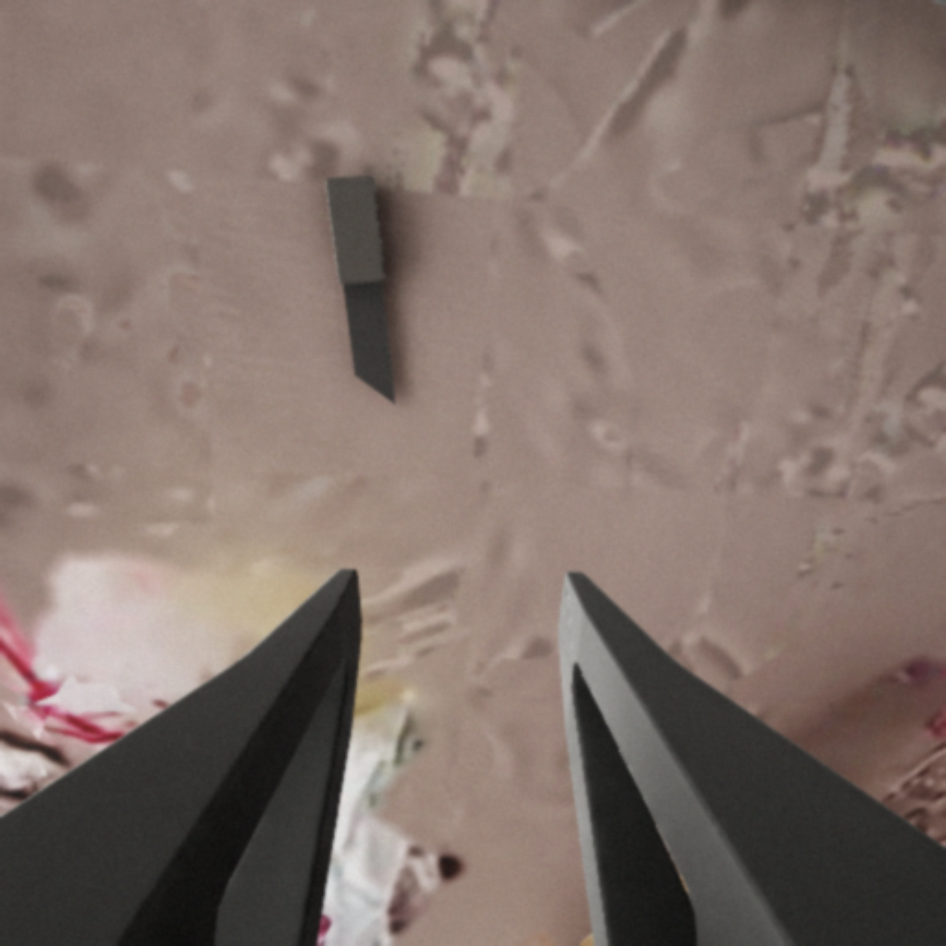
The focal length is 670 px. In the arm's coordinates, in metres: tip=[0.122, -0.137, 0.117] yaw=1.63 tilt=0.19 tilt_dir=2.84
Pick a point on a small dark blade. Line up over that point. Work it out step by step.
Small dark blade: pixel (364, 231)
Spot straight below the gripper: (439, 402)
Error right in the image ~ -0.022 m
Error up in the image ~ 0.054 m
Image right, in the arm's axes = (cos(yaw), sin(yaw)) = (cos(1.63), sin(1.63)) = (-0.059, 0.998)
Image up, in the arm's axes = (-sin(yaw), cos(yaw)) = (-0.998, -0.059)
Move = error right * image right + error up * image up = -0.022 * (-0.059, 0.998) + 0.054 * (-0.998, -0.059) = (-0.053, -0.025) m
Goal = tip + move = (0.122, -0.137) + (-0.053, -0.025) = (0.069, -0.162) m
Length of the move = sqrt((-0.053)**2 + (-0.025)**2) = 0.059 m
Lined up before the move (within 0.02 m)? 0.059 >= 0.02, so no
